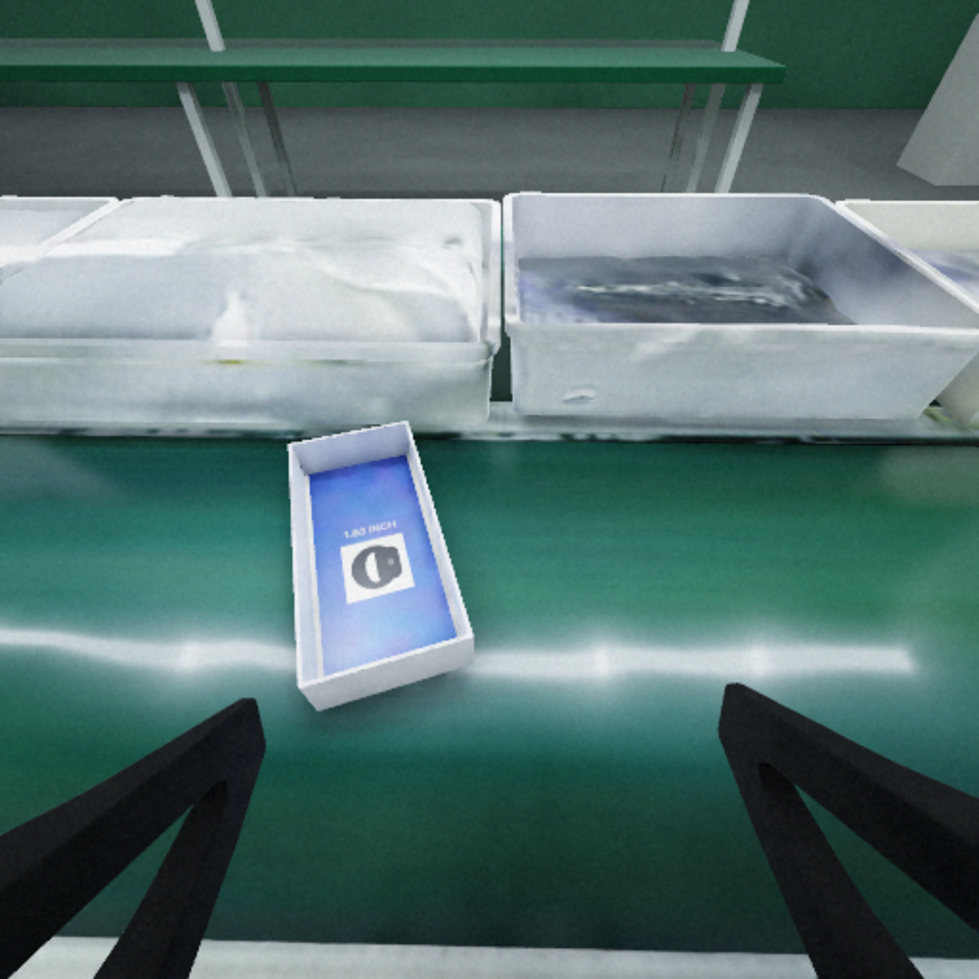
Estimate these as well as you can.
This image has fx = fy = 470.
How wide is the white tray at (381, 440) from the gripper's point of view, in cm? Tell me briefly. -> The white tray at (381, 440) is roughly 7.0 cm across.
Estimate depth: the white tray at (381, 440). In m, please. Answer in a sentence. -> In camera coordinates, the white tray at (381, 440) has a depth of 0.288 m.
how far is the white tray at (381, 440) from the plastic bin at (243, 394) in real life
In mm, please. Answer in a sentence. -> The segment joining the plastic bin at (243, 394) and the white tray at (381, 440) has a length of 98 mm.
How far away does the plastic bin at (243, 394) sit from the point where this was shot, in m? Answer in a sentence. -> Seen from the camera, the plastic bin at (243, 394) lies at a depth of 0.304 m.
